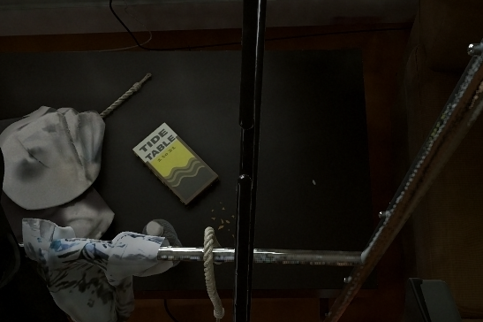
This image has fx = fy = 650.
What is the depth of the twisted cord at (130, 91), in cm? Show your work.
Physical size: about 15.0 cm
Endpoints: (101, 117), (150, 74)
Size in the image = sqrt((150 - 101)^2 + (117 - 74)^2) = 65 px
Depth = focal length * physical size / size in the image = 650 * 15.0 / 65 = 150.0 cm
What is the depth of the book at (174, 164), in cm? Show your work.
Physical size: about 9.4 cm
Endpoints: (160, 179), (191, 148)
Size in the image = sqrt((191 - 160)^2 + (179 - 148)^2) = 44 px
Depth = focal length * physical size / size in the image = 650 * 9.4 / 44 = 138.9 cm
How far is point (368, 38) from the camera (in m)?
2.074
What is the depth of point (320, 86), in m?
1.490
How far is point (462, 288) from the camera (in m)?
1.286
